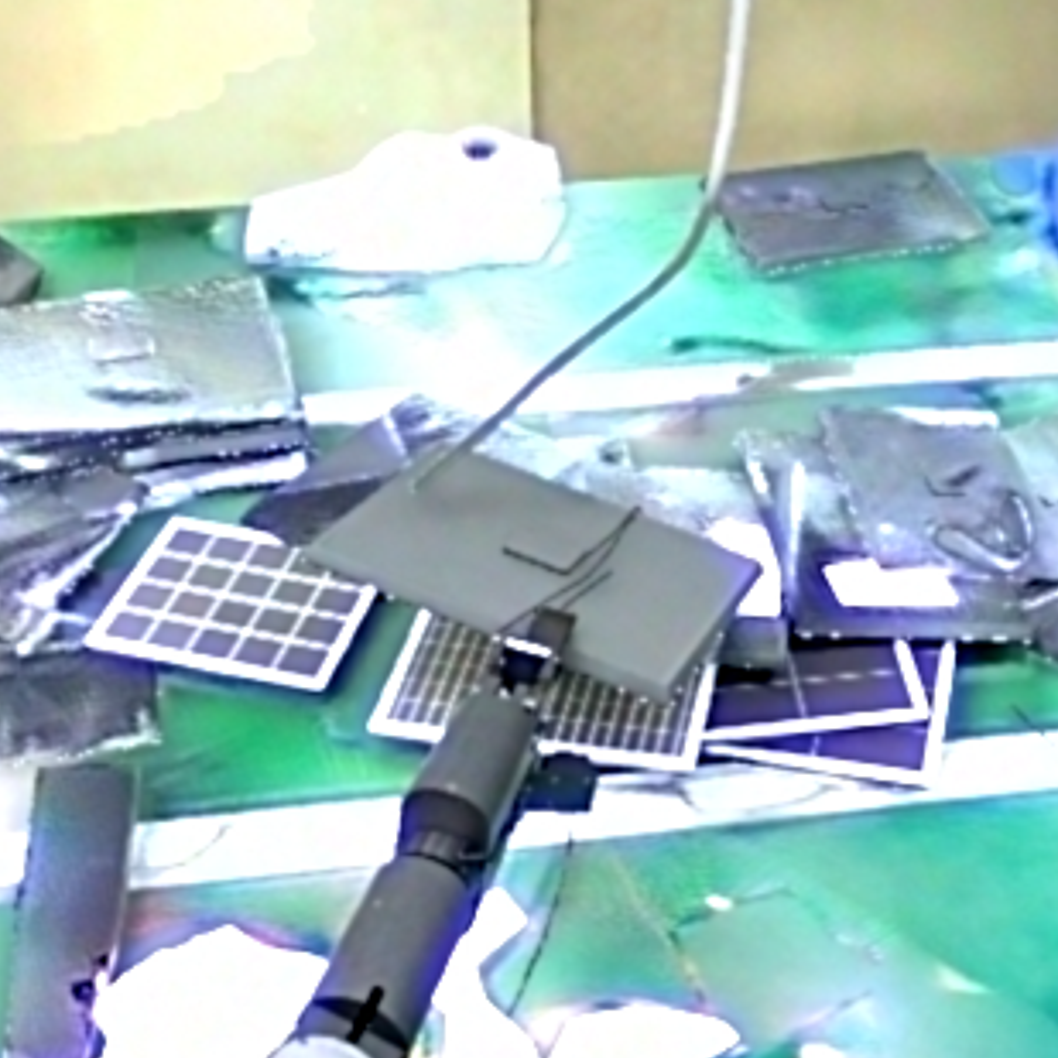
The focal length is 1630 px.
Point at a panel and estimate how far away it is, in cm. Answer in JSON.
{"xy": [902, 470], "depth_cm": 119.3}
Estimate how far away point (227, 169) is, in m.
2.305
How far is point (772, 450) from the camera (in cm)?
121.3
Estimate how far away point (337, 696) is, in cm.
108.4
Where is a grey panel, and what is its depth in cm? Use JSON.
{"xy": [463, 570], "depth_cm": 94.2}
